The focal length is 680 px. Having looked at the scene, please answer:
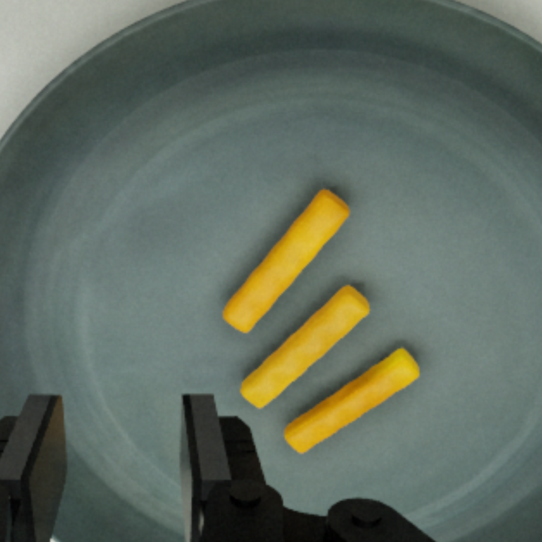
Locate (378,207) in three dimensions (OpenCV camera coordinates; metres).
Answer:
(0.034, -0.020, 0.215)

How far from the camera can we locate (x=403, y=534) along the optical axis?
9.6 centimetres

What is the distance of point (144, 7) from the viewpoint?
0.652 ft

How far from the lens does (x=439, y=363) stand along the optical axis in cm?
23.6

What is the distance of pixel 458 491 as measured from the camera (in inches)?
10.21

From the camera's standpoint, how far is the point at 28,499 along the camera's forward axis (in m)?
0.10

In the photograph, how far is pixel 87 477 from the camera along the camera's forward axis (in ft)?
0.86

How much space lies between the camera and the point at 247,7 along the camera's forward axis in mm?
167

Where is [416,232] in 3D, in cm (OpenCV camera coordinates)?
(4.7, -1.3, 21.8)

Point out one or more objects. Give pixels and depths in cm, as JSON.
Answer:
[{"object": "toy french fry", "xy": [368, 397], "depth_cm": 23.3}]

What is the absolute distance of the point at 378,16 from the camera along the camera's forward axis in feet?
0.56
